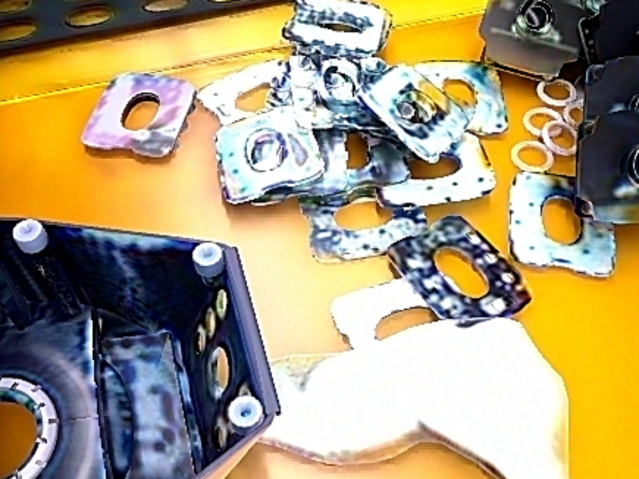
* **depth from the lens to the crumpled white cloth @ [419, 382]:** 213 millimeters
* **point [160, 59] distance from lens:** 334 millimeters
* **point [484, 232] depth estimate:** 275 millimeters
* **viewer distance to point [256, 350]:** 173 millimeters
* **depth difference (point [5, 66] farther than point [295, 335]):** 85 millimeters
